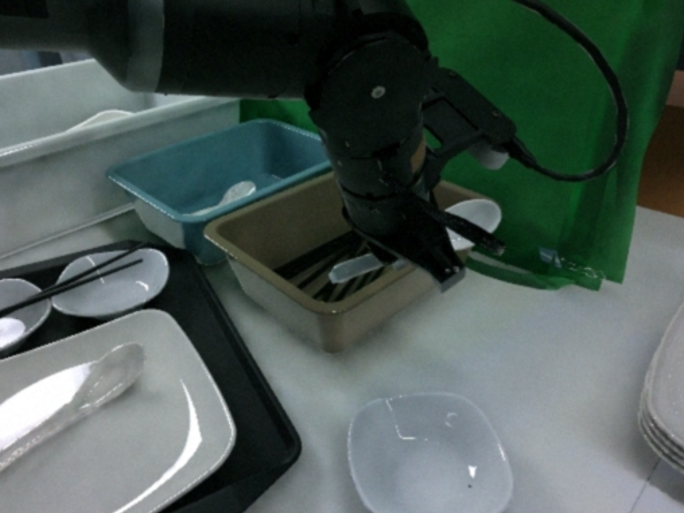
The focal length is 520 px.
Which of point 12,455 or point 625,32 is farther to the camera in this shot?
point 625,32

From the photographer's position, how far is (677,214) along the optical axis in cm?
79.3

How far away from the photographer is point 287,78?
0.203 metres

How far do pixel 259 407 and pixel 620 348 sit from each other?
386 millimetres

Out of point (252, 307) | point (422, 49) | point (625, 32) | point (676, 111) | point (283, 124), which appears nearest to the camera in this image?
point (422, 49)

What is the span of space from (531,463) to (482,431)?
51mm

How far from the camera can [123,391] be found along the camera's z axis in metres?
0.484

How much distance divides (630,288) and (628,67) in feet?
0.900

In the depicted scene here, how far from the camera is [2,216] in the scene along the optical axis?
68.3cm

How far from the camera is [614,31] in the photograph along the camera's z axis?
0.492 m

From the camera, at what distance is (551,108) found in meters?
0.583

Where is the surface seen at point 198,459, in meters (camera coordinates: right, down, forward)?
(-0.117, 0.167, 0.425)

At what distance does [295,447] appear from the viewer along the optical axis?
0.438 meters

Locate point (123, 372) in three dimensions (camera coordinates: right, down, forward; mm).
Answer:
(-212, 112, 502)

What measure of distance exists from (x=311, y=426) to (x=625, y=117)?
362mm

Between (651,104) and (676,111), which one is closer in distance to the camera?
(651,104)

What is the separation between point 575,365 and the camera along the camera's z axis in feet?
1.760
